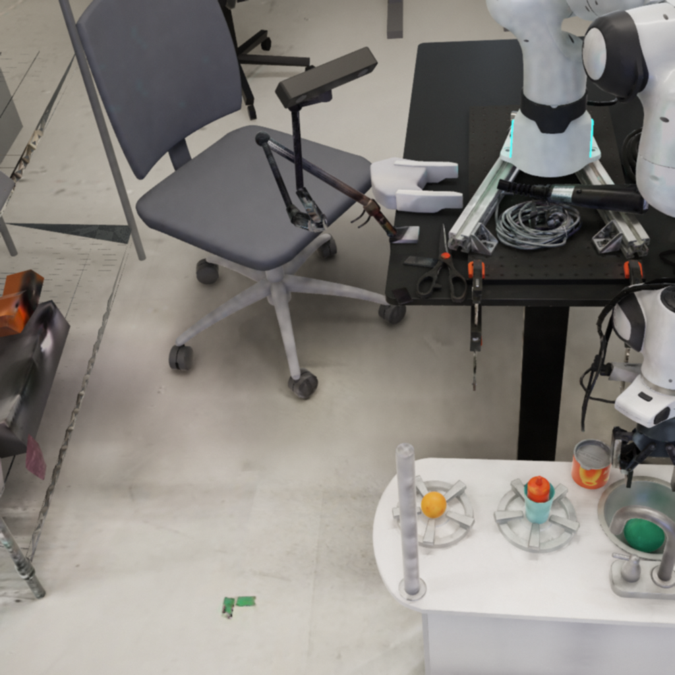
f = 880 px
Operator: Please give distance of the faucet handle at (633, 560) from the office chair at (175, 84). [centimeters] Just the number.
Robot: 158
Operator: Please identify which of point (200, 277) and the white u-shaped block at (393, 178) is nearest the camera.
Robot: white u-shaped block at (393, 178)
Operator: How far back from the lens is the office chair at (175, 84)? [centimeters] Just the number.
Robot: 223
